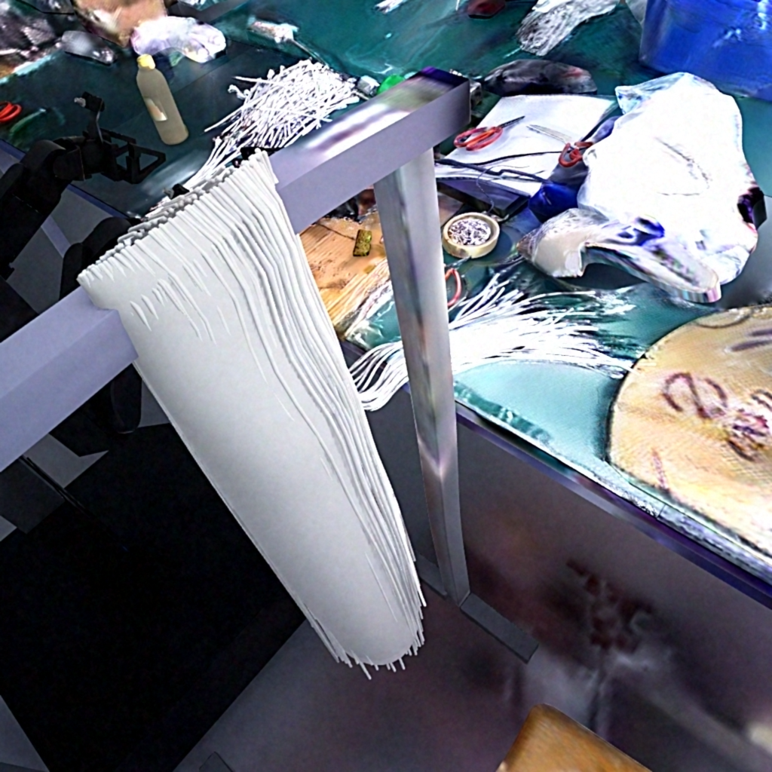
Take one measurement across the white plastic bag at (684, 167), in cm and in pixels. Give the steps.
Real size ≈ 25.8 cm
Edges: (613, 128), (766, 211)
Apparent size = √((766 - 613)² + (211 - 128)²) = 174 px
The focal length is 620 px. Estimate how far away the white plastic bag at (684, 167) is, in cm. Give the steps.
Depth = focal length · real size / apparent size = 620 · 25.8 / 174 = 91.9 cm
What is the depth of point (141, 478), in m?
1.470
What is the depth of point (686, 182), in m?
0.908
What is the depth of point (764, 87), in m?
1.174
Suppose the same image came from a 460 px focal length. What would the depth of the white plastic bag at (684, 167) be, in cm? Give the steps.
Depth = focal length · real size / apparent size = 460 · 25.8 / 174 = 68.2 cm
